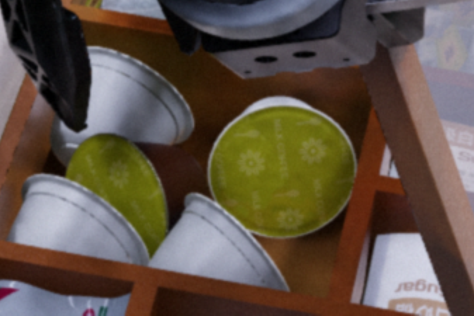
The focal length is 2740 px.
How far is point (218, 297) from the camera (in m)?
0.903
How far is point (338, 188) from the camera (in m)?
0.985
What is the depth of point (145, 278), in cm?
90.7
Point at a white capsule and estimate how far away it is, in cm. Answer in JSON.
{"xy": [297, 165], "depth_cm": 97.9}
